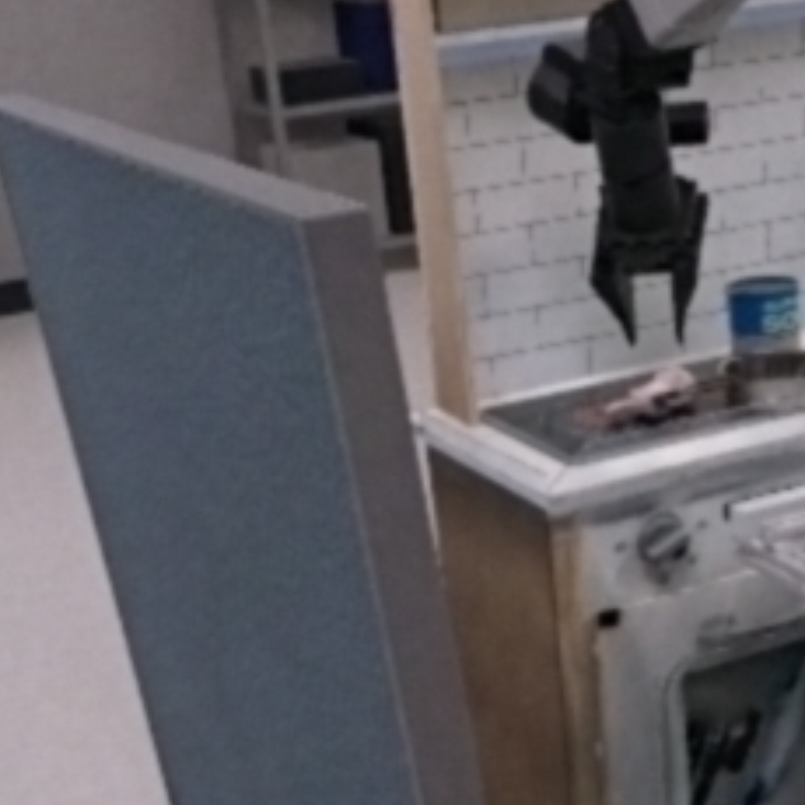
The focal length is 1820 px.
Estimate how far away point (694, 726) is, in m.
1.512
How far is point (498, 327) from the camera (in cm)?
162.0
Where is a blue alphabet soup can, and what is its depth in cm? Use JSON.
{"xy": [764, 320], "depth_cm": 158.2}
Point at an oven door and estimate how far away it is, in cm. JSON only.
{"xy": [719, 740], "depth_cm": 152.9}
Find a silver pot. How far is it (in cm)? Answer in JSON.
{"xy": [757, 376], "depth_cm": 158.9}
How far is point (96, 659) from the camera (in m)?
2.908
